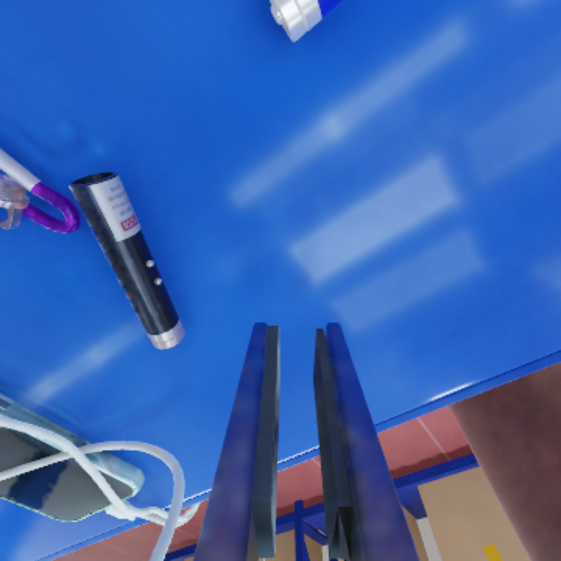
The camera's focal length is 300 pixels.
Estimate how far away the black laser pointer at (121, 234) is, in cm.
10.0
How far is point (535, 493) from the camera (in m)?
0.26
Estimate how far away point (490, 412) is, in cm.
31.5
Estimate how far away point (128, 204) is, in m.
0.09
